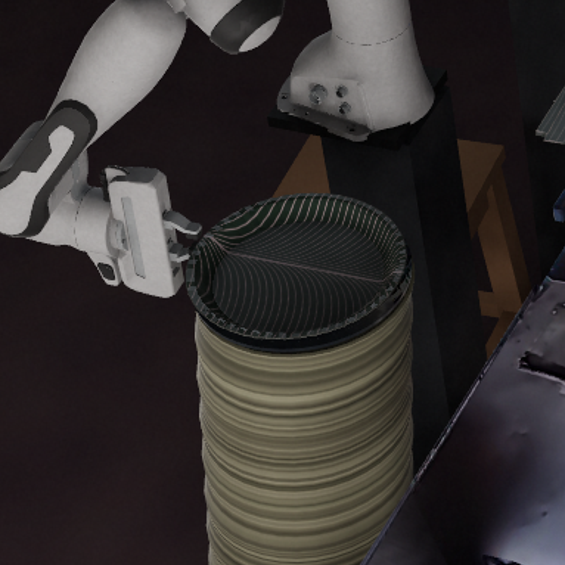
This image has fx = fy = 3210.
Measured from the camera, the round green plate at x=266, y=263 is 4.3 m away.
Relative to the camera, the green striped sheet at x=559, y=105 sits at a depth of 4.5 m.
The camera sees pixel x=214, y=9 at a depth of 4.0 m.
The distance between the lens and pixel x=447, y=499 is 4.0 m.
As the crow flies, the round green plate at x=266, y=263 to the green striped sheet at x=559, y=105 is 0.5 m.
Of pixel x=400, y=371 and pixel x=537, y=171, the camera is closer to pixel x=400, y=371.
